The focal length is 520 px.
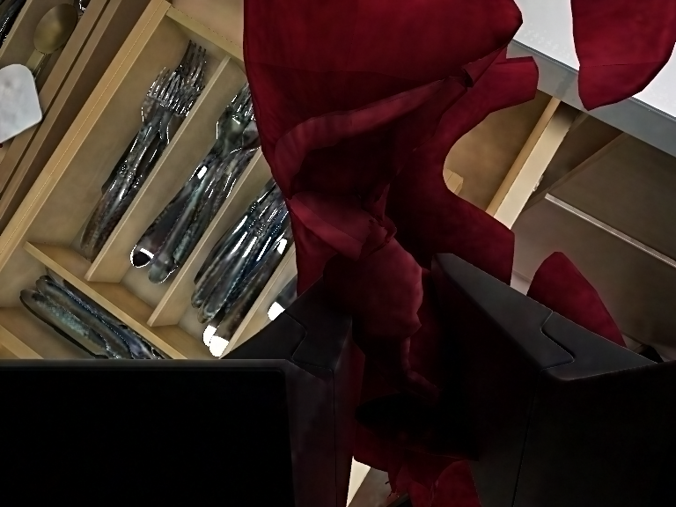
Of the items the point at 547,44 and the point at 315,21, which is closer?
the point at 315,21

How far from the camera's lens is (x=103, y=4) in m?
0.44

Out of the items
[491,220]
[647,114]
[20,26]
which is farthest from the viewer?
[20,26]

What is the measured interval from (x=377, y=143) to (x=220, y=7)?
19.27 inches

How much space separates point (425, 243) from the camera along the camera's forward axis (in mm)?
136

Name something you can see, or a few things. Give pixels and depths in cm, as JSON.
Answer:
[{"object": "fork", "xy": [228, 276], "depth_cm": 43.1}, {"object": "knife", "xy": [81, 332], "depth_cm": 46.2}]

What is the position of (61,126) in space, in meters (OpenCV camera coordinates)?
(-0.236, -0.108, 0.444)

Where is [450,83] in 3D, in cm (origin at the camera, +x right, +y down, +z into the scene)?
(1.5, -2.2, 6.8)

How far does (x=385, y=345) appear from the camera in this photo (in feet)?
0.25

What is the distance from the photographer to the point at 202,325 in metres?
0.47

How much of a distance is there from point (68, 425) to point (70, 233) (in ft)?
1.64

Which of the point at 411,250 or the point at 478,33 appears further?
the point at 411,250

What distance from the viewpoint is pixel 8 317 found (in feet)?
1.48

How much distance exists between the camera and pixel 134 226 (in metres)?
0.45

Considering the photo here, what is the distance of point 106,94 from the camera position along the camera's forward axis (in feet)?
1.42

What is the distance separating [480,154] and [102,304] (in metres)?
0.34

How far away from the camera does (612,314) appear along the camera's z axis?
89.5 cm

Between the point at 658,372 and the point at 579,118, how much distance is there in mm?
394
